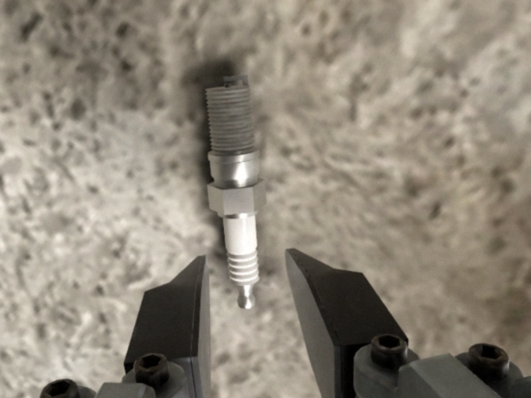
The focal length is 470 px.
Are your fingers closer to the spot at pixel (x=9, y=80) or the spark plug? The spark plug.
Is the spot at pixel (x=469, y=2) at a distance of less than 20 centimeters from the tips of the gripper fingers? Yes.
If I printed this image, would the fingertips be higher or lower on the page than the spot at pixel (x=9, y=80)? Lower.
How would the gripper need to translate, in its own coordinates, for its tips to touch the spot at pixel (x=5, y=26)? 7.1 centimeters left, then 6.5 centimeters up, then 2.7 centimeters forward.
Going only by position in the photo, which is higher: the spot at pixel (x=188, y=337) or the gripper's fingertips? The gripper's fingertips.
